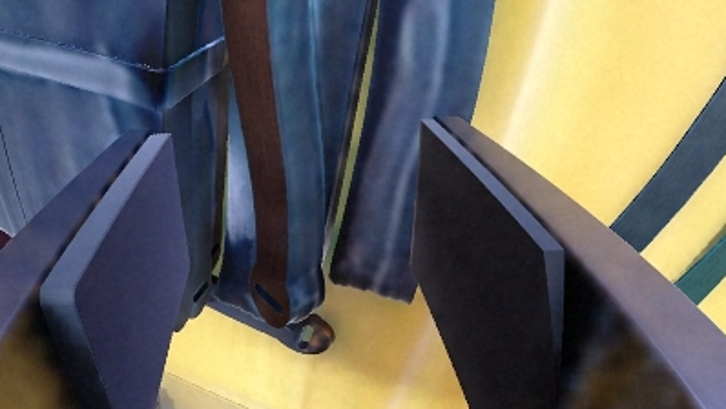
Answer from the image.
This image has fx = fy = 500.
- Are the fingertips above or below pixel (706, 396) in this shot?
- Above.
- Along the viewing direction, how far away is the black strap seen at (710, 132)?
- 12.9 cm.
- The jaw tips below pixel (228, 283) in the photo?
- No.
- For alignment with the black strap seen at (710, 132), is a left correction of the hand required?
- No.
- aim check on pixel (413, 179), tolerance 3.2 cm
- No.
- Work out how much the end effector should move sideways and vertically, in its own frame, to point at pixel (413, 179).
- Right: 4.4 cm; down: 3.3 cm.
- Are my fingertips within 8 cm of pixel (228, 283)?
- No.
